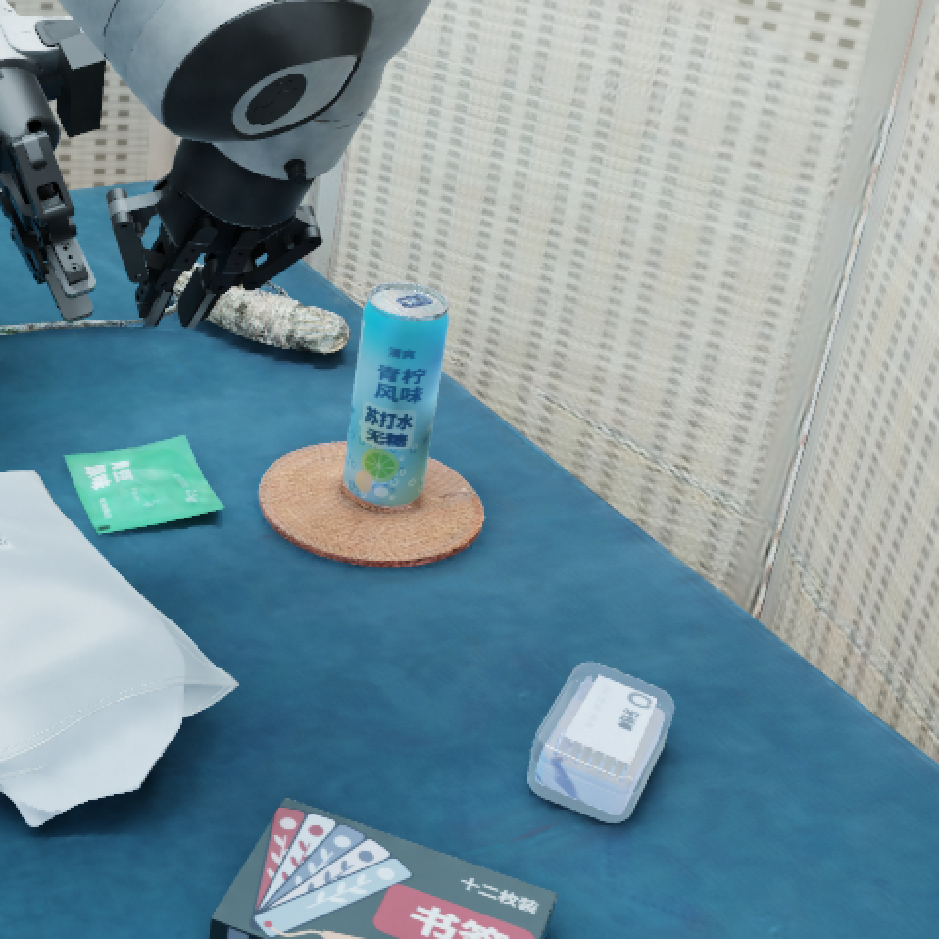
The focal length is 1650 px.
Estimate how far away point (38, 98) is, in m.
1.142
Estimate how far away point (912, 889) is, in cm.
84.8
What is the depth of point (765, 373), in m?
1.343
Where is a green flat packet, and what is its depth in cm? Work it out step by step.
Location: (132, 498)
Opposite edges: (78, 495), (202, 474)
Size in pixels = sqrt((202 - 78)**2 + (495 - 474)**2) = 126 px
Physical size ~ 8.7 cm
Depth = focal length * physical size / size in pixels = 1650 * 8.7 / 126 = 113.9 cm
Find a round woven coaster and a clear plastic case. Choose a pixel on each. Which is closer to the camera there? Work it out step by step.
Round woven coaster: at (347, 528), depth ~ 110.2 cm
Clear plastic case: at (598, 694), depth ~ 91.7 cm
Depths: 91.7 < 110.2
Closer: clear plastic case
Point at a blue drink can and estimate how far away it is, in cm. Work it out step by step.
Location: (395, 326)
Opposite edges: (378, 507), (410, 282)
Size in pixels = sqrt((410 - 378)**2 + (507 - 282)**2) = 227 px
Physical size ~ 15.4 cm
Depth = focal length * physical size / size in pixels = 1650 * 15.4 / 227 = 111.9 cm
